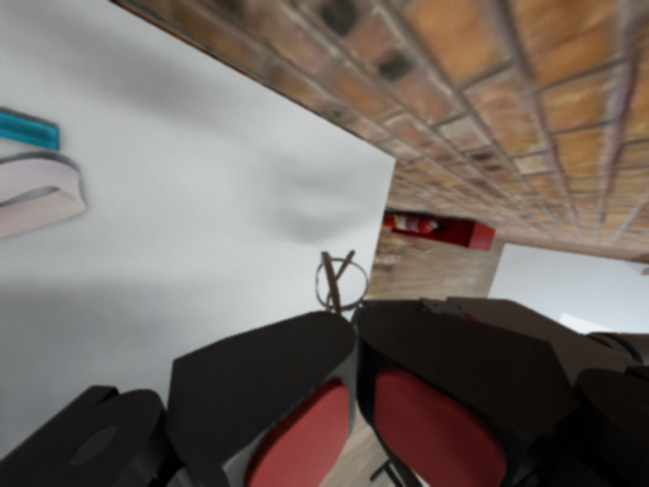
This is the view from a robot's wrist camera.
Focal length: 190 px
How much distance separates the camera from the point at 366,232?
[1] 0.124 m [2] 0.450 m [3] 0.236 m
[2] 0.450 m
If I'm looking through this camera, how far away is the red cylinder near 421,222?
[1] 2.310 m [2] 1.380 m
[2] 1.380 m
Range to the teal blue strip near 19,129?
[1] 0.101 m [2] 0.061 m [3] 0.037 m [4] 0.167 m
[4] 0.167 m
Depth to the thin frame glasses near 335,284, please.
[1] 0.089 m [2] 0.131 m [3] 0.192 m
[2] 0.131 m
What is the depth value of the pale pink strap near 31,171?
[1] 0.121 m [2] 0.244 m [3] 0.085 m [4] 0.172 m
[4] 0.172 m
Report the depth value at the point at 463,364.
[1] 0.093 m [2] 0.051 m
[2] 0.051 m
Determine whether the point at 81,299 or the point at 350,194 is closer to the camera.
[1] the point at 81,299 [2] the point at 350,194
[1] the point at 81,299
